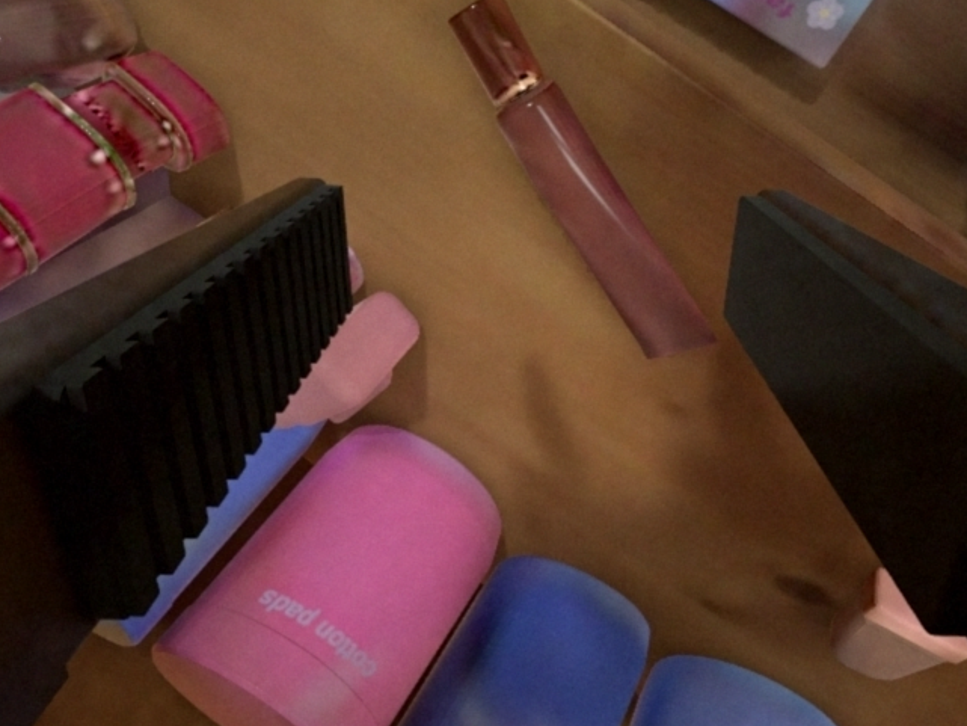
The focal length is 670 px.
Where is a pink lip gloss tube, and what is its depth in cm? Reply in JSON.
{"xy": [566, 174], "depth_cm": 17.7}
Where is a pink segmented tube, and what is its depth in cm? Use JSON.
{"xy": [82, 139], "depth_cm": 20.5}
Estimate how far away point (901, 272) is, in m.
0.07
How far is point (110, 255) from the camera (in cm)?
26.0
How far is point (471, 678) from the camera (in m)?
0.29
